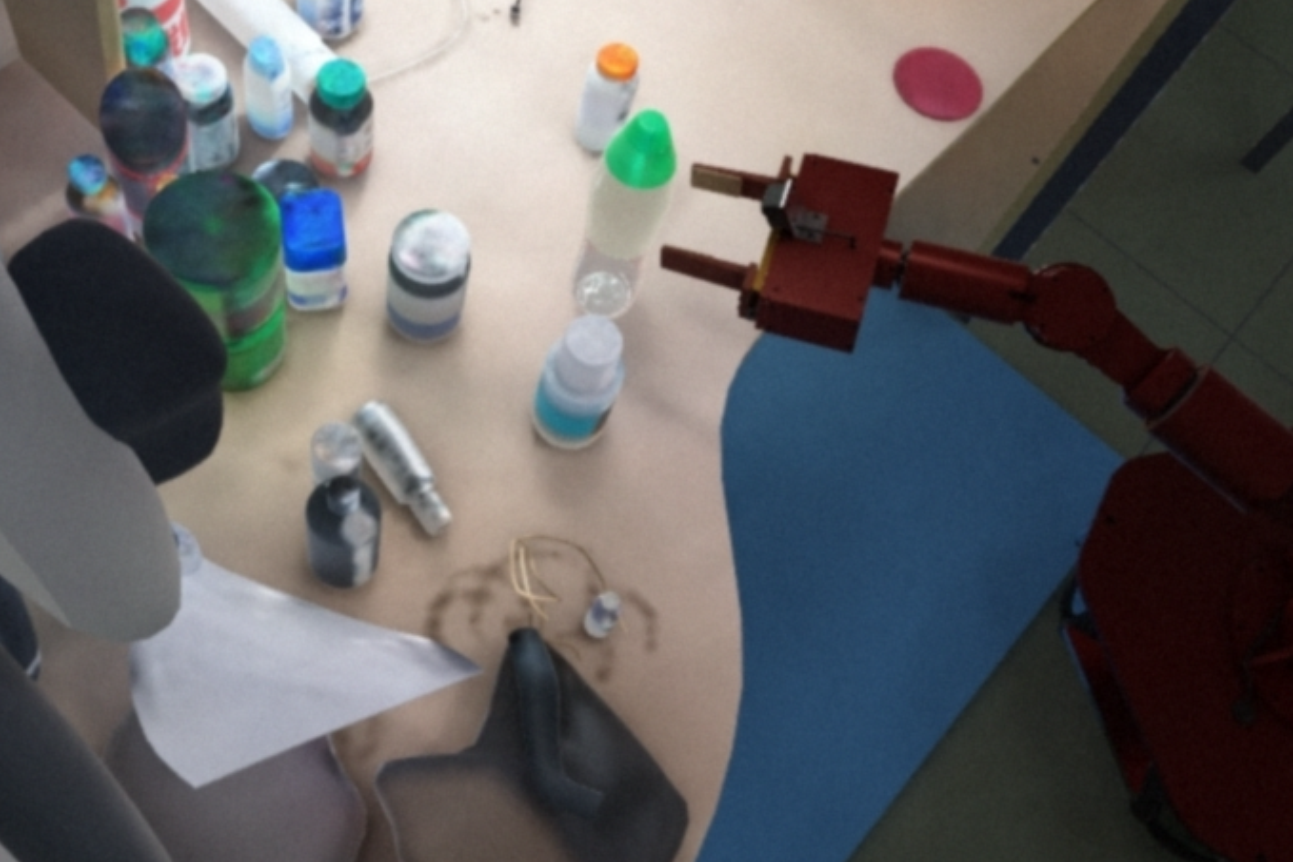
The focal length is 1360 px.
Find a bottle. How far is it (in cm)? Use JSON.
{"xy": [627, 223], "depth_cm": 101.3}
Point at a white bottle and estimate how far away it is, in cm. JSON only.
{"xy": [602, 107], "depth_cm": 117.2}
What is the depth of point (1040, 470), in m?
1.995
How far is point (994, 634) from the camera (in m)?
1.862
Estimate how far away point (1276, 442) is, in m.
0.961
